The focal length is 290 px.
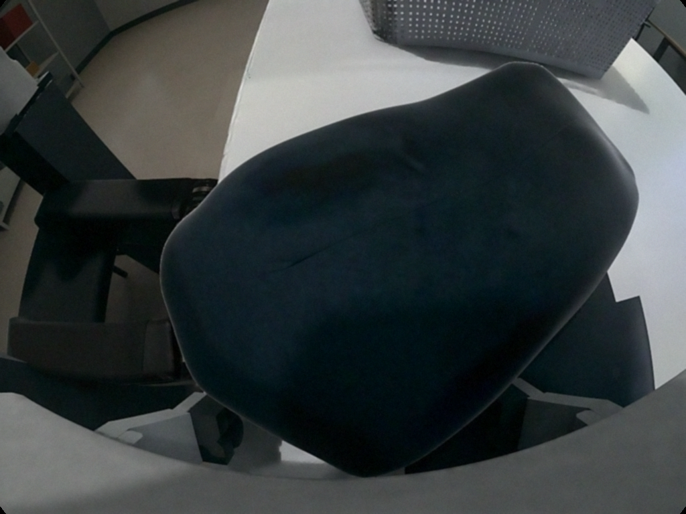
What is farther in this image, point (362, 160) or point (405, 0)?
point (405, 0)

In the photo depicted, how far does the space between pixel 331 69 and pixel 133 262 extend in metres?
1.158

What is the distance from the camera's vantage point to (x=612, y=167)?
70mm

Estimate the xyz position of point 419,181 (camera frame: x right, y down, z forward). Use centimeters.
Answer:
(1.8, -1.8, 6.5)

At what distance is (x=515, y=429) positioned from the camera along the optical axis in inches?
2.51

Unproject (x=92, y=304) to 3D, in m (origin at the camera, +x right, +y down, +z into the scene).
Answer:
(-0.515, 0.097, 0.440)

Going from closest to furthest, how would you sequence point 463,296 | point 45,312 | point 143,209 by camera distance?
point 463,296 < point 143,209 < point 45,312

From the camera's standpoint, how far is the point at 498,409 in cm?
6.6

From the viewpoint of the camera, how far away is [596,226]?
61mm

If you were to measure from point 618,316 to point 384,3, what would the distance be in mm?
244

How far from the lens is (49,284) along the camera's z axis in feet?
1.494

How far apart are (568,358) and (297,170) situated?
13.2 centimetres

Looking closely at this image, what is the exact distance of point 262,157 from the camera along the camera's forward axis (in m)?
0.070

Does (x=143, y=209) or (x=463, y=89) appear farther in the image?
(x=143, y=209)

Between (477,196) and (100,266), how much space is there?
0.686m

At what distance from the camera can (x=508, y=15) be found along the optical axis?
0.145 meters

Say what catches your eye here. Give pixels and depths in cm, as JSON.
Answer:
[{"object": "black pencil case", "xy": [439, 283], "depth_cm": 5.4}]

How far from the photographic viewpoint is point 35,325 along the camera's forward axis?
291 millimetres
